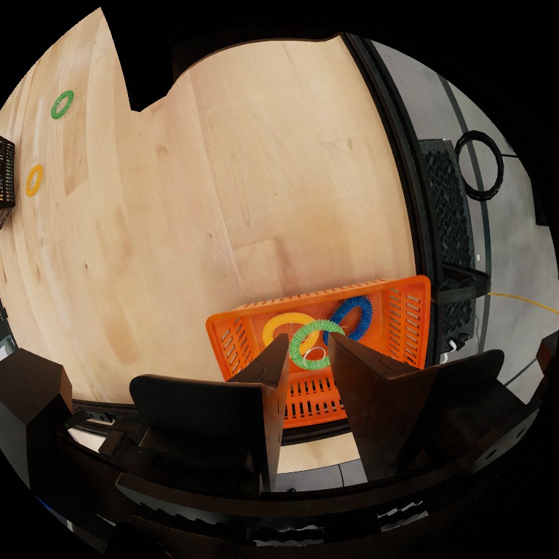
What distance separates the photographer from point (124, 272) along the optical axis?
0.19 meters

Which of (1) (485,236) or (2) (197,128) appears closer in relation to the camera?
(2) (197,128)

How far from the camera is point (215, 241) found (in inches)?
7.19

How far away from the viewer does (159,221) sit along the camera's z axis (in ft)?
0.58

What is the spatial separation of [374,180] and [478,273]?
14.5 cm

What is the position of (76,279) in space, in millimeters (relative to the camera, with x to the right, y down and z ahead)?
(-244, 0, 192)

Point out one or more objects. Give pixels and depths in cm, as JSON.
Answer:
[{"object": "green coiled ring", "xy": [298, 358], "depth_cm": 18.4}]

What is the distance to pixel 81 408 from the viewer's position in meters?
0.22

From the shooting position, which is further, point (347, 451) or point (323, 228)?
point (347, 451)

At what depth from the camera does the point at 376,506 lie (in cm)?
2.0

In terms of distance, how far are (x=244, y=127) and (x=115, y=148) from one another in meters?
0.14

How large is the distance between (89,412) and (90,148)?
0.37 metres

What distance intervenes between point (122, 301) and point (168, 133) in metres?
0.17

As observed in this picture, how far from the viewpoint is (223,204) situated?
0.576 ft

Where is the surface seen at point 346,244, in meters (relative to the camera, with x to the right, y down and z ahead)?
(0.056, -0.029, 0.182)

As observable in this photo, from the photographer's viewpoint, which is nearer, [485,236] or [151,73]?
[151,73]

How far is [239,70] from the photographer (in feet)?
0.47

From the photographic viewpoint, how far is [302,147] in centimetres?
16.4
